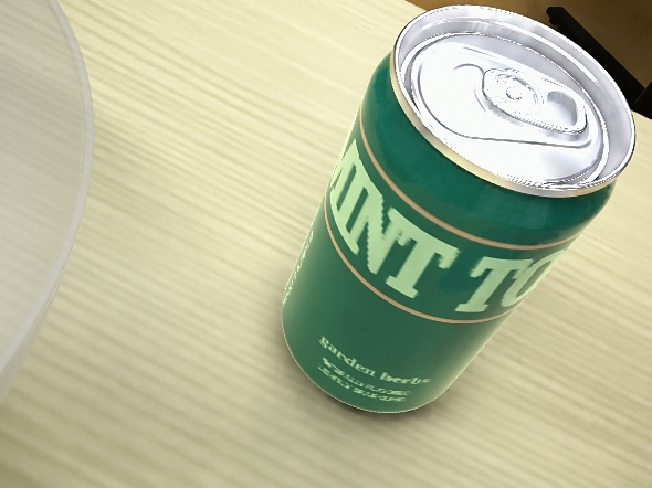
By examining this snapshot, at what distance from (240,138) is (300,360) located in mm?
95

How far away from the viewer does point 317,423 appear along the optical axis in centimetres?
22.4

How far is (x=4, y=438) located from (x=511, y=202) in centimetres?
13.9

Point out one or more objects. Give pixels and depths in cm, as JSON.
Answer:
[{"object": "green soda can", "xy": [408, 218], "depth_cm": 16.1}]

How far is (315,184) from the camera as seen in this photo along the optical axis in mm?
277

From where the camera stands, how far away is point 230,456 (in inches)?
8.32

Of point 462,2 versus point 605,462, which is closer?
point 605,462

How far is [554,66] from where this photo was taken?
0.584ft

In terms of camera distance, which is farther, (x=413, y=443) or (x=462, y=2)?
(x=462, y=2)

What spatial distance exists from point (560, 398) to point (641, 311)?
5.5 centimetres

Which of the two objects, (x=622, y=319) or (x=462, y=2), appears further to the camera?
(x=462, y=2)

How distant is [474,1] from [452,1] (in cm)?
5.6

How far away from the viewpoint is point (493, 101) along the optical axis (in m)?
0.160

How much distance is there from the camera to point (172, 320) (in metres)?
0.231

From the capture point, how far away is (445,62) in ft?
0.553

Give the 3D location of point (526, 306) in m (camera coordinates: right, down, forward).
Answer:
(0.068, 0.021, 0.270)

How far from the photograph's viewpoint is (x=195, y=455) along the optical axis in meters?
0.209

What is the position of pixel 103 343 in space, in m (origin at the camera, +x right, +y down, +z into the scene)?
(-0.063, 0.028, 0.221)
